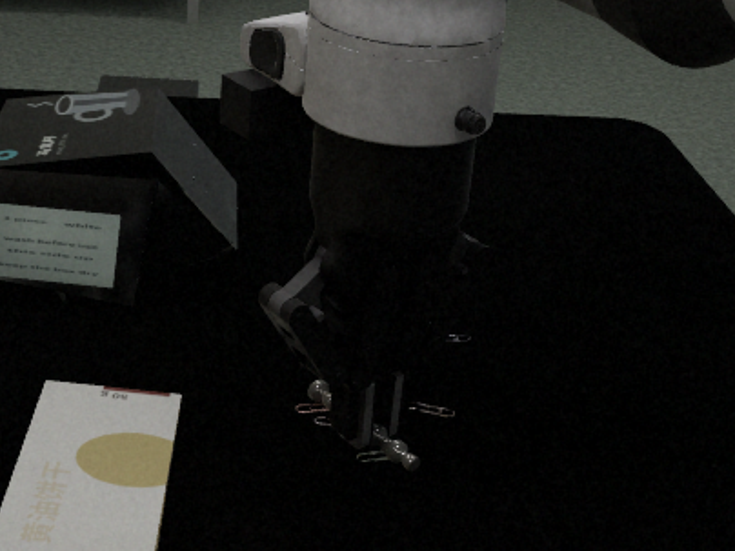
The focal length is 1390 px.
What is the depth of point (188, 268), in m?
0.851
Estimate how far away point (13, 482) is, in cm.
65.1
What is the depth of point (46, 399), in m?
0.718
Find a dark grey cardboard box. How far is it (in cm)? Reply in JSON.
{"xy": [84, 220], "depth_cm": 82.6}
